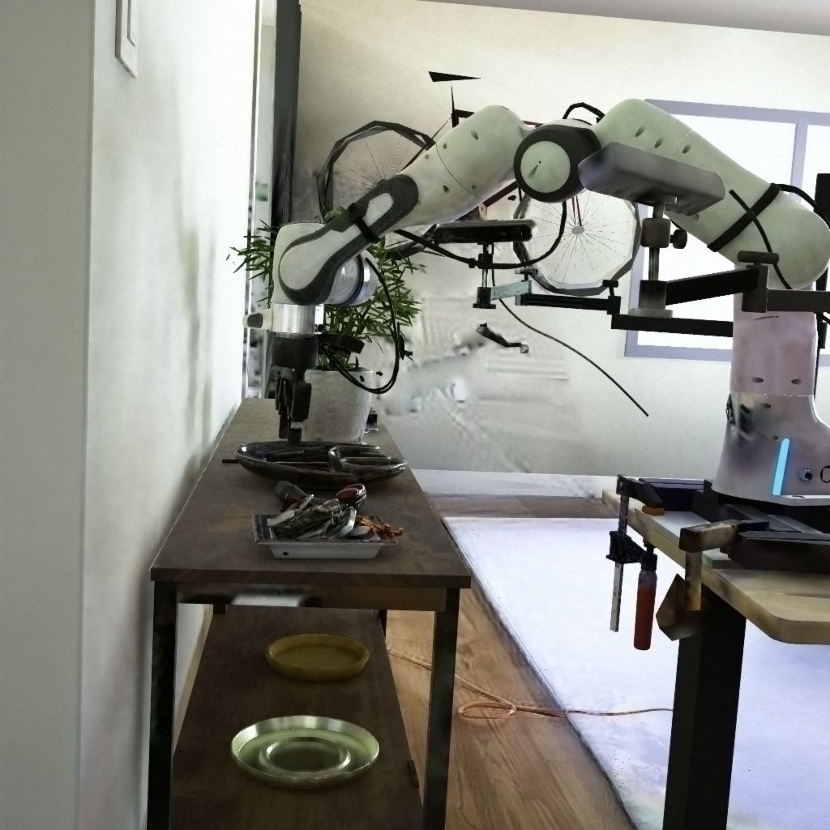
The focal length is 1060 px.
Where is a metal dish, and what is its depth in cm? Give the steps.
Location: (280, 759)
Edges: (231, 752), (378, 752)
Size in pixels = 378 - 231 = 147 px
Actual size ≈ 20.3 cm
Distance from the camera = focal length × actual size / size in pixels = 1060 × 20.3 / 147 = 146.4 cm
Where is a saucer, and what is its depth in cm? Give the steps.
Location: (314, 664)
Edges: (265, 657), (368, 657)
Size in pixels = 368 - 265 = 103 px
Actual size ≈ 17.5 cm
Distance from the camera = focal length × actual size / size in pixels = 1060 × 17.5 / 103 = 180.1 cm
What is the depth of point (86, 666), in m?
0.866
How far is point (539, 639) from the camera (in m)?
3.345
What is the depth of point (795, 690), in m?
3.019
